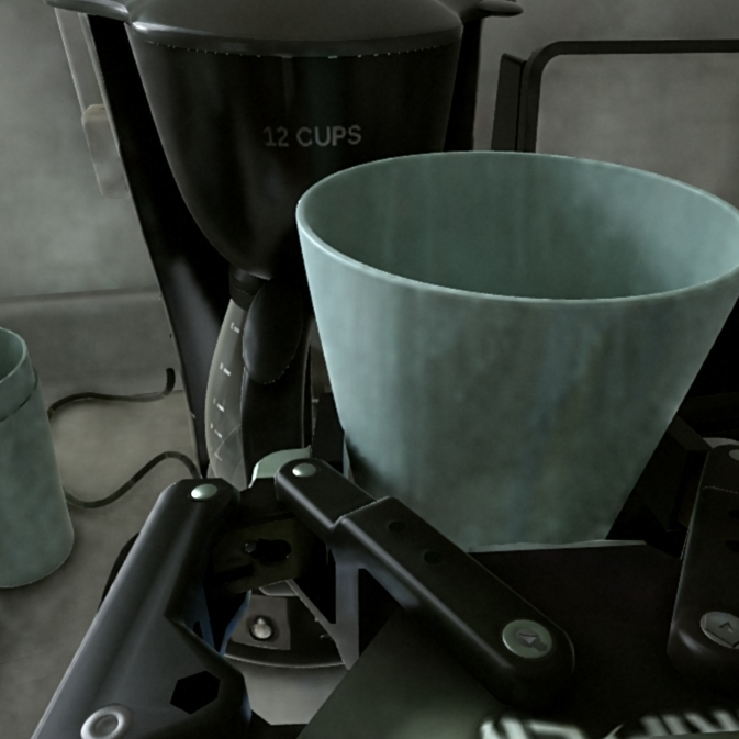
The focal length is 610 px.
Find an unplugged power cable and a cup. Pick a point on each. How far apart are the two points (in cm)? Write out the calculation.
Unplugged power cable: pixel (198, 476), depth ≈ 36.9 cm
Cup: pixel (556, 385), depth ≈ 9.6 cm
Offset in the image plane ≈ 15.2 cm
Depth offset = 36.9 - 9.6 = 27.3 cm
Total distance = sqrt(offset in the image plane^2 + depth offset^2) = sqrt(15.2^2 + 27.3^2) = 31.2 cm
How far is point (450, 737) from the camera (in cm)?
6.9
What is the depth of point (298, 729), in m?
0.08
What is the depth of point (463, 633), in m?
0.08
